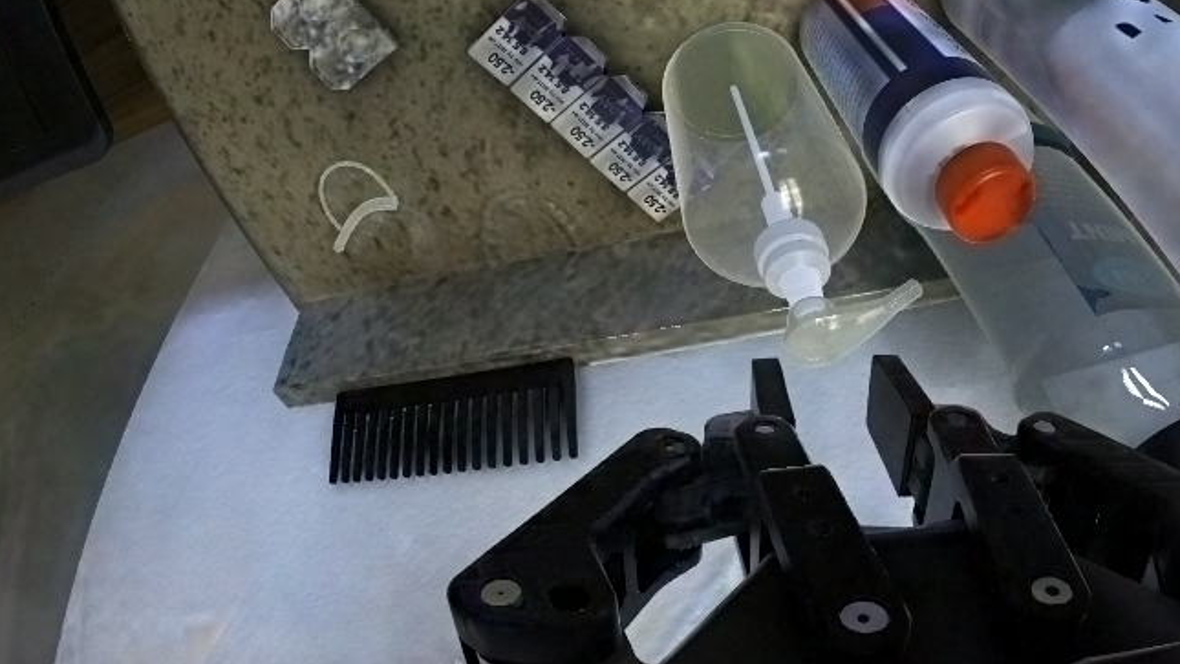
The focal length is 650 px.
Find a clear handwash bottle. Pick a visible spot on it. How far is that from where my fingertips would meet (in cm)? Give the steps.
Where the fingertips would meet: pixel (822, 391), depth ≈ 16.9 cm
Clear handwash bottle: pixel (771, 172), depth ≈ 22.0 cm
Forward = object depth - fingertip depth = 22.0 - 16.9 = 5.1 cm
Right of the fingertips ≈ -0.7 cm
Down from the fingertips ≈ -6.7 cm
Straight-line distance = √(forward² + right² + down²) = √(5.1² + (-0.7)² + (-6.7)²) = 8.4 cm
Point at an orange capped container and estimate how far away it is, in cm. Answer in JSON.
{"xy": [888, 110], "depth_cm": 22.0}
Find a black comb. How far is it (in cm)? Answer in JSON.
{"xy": [558, 374], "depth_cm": 34.3}
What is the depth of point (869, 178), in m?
0.383
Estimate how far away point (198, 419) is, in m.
0.364
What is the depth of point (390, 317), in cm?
37.8
